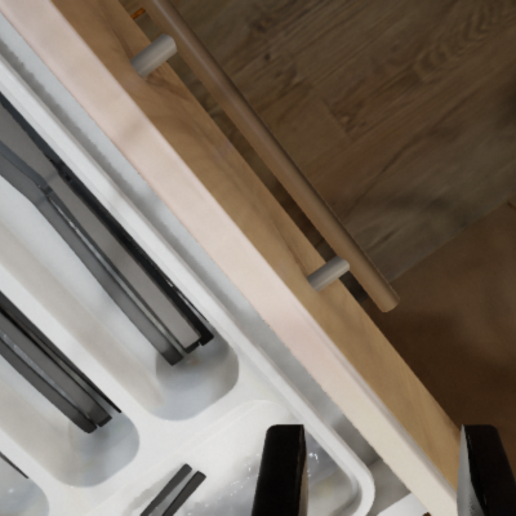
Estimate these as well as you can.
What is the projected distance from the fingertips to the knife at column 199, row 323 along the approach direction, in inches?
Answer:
9.0in or so.
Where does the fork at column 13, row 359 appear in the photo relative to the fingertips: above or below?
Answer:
The fork at column 13, row 359 appears above the fingertips in the photo.
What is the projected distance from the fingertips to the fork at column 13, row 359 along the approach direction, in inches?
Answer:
8.6in or so.
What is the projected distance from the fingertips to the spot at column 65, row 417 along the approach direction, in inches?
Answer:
8.8in or so.
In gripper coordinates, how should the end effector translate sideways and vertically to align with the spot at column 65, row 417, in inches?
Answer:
It's 6.6in left and 4.9in down.
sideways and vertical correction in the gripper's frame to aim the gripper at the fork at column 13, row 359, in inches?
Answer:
Shift 7.4in left and 3.3in down.
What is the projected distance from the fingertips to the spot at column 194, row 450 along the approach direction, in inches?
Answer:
9.2in or so.
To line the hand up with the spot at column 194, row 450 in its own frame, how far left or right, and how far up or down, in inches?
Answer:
Move the gripper 3.9in left and 6.0in down.
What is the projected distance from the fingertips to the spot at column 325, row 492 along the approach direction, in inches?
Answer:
8.5in or so.
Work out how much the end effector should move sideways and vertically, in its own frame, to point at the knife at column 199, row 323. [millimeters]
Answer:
It's 88mm left and 68mm down.
